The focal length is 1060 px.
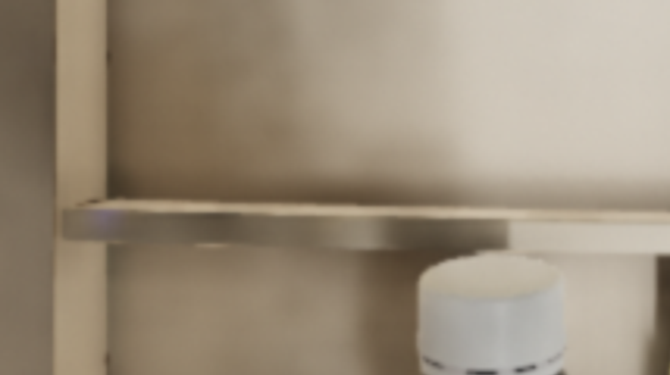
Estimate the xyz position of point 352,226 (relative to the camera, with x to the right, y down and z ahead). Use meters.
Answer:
(0.003, 0.007, 0.186)

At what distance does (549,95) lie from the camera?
0.668ft

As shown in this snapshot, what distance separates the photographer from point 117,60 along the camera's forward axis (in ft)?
0.721

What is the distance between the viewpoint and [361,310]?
212 millimetres

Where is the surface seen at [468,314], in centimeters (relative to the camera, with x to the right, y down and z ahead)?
(1.8, 1.7, 14.3)

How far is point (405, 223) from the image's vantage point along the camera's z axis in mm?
185

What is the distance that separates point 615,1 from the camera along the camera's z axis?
0.201m

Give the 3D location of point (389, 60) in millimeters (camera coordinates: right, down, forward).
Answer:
(11, -25, 209)

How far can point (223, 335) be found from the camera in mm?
217

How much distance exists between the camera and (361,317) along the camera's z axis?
0.695 ft

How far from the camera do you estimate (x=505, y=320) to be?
0.142m

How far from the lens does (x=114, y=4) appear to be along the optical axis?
0.220m
